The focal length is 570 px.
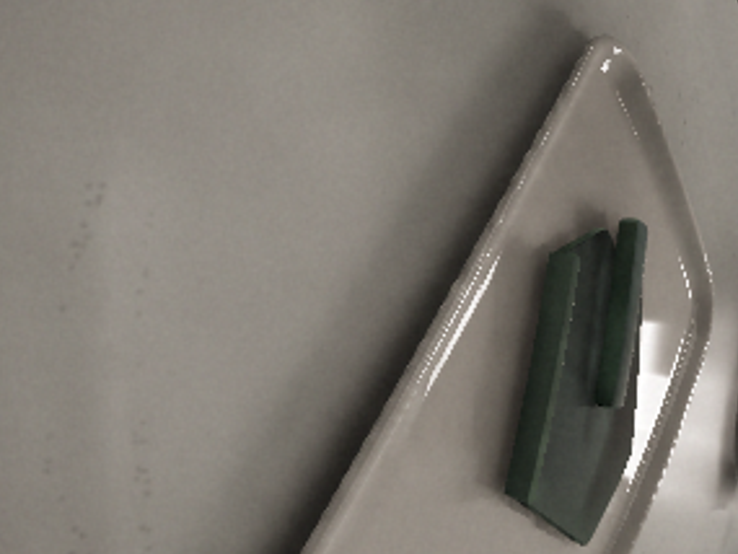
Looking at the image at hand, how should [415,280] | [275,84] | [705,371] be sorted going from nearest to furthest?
[275,84] < [415,280] < [705,371]

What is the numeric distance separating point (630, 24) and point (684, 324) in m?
0.163

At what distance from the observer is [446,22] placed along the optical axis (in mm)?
160

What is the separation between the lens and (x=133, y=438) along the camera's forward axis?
0.344 feet

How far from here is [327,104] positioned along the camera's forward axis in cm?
13.4

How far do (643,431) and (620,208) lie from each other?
0.372ft

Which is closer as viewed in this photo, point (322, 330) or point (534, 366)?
point (322, 330)

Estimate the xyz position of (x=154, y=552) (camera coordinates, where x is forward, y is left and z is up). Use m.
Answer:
(0.106, 0.047, -0.057)

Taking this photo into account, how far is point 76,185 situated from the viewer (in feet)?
0.321

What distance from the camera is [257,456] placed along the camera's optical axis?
12.3 cm

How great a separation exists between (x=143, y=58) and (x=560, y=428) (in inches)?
6.80

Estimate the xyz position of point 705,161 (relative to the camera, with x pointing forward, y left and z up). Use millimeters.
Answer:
(313, -207, 80)

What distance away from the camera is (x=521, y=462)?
17.4 cm

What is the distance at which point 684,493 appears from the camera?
32.6 cm

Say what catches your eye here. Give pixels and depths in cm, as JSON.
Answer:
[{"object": "dark green scoop", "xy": [594, 311], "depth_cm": 20.3}]

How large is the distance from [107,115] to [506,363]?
0.134 meters

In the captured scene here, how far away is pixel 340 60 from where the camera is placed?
0.136 m

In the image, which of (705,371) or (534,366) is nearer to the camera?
(534,366)
